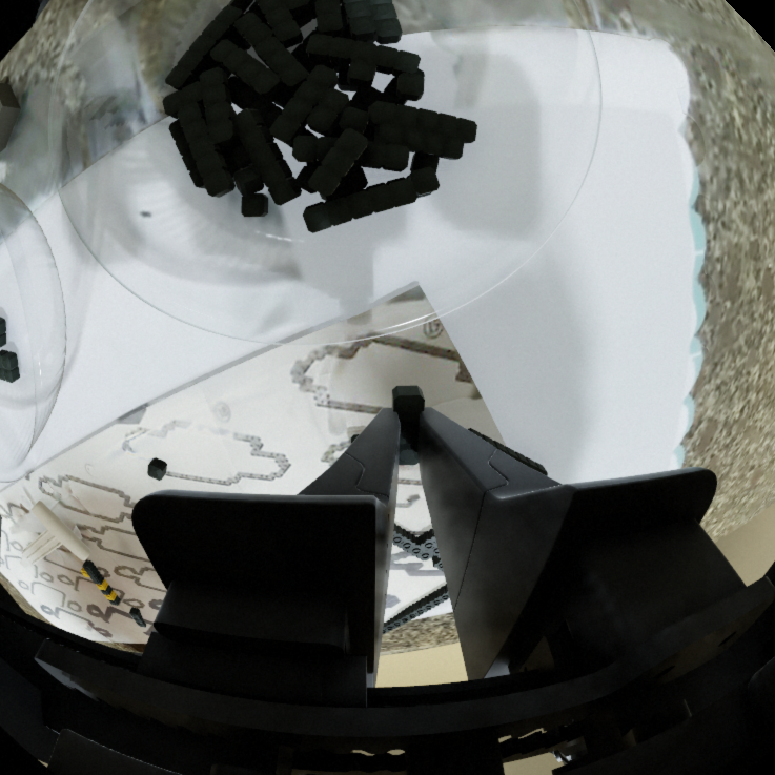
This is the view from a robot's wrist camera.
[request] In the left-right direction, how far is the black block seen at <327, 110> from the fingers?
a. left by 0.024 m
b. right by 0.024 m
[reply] a
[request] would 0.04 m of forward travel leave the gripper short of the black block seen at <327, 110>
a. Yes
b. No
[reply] b
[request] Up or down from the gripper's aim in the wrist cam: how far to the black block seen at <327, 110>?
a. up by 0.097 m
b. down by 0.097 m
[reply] a
